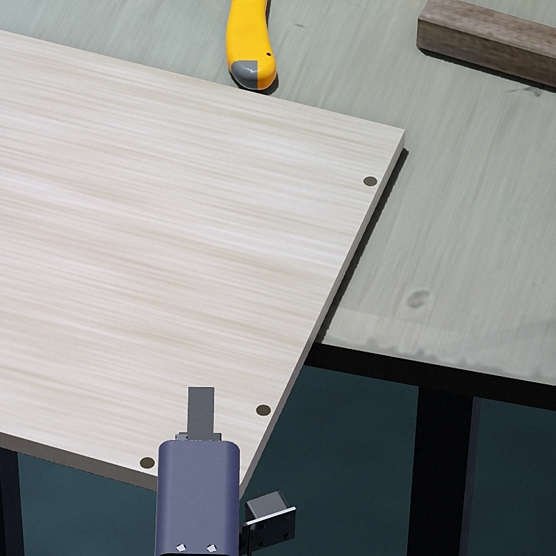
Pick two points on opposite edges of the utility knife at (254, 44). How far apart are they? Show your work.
Physical size ≈ 3.2 cm
Edge pixels: (226, 44), (270, 44)
Apparent size = 270 - 226 = 44 px
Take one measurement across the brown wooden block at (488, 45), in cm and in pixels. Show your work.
Physical size ≈ 4.1 cm
Edge pixels: (483, 65), (498, 11)
Apparent size = √((498 - 483)² + (65 - 11)²) = 56 px
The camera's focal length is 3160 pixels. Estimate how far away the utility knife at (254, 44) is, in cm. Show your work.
Depth = focal length · physical size / apparent size = 3160 · 3.2 / 44 = 229.8 cm
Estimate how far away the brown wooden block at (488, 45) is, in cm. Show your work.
Depth = focal length · physical size / apparent size = 3160 · 4.1 / 56 = 231.4 cm
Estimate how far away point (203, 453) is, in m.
1.798
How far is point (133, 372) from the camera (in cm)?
207.5
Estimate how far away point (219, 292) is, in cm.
212.2
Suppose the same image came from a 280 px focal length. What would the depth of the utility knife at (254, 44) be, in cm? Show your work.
Depth = focal length · physical size / apparent size = 280 · 3.2 / 44 = 20.4 cm
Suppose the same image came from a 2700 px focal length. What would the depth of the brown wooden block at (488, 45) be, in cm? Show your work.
Depth = focal length · physical size / apparent size = 2700 · 4.1 / 56 = 197.7 cm
